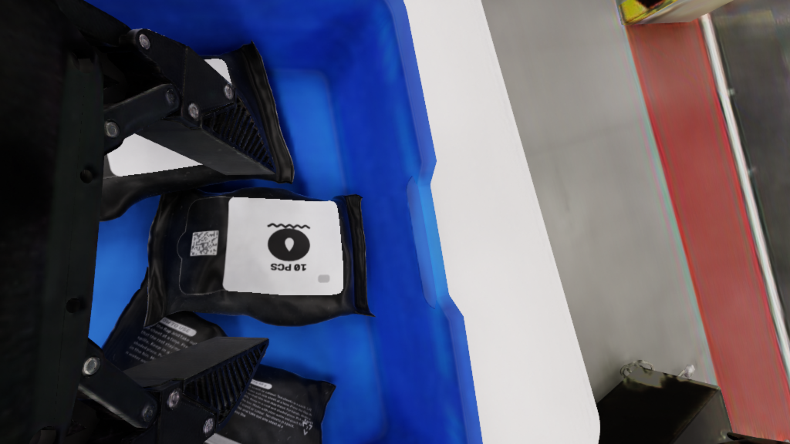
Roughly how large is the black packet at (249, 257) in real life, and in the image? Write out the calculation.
Real span ≈ 12.3 cm
Endpoints: (148, 258), (365, 256)
Span in the image = sqrt((365 - 148)^2 + (258 - 256)^2) = 217 px
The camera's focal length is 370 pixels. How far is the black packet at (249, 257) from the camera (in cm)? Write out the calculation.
Depth = focal length * real span / span in the image = 370 * 12.3 / 217 = 21.0 cm
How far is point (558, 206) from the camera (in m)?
1.51
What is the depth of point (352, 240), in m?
0.25
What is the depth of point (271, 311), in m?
0.21
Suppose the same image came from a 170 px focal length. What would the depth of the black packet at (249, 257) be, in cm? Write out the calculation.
Depth = focal length * real span / span in the image = 170 * 12.3 / 217 = 9.6 cm
